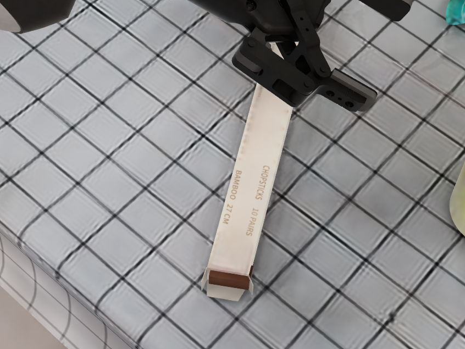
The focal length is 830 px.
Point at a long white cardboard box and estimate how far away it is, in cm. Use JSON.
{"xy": [233, 266], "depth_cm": 68.7}
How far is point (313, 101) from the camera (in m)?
0.79
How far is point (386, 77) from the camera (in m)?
0.81
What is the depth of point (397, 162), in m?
0.77
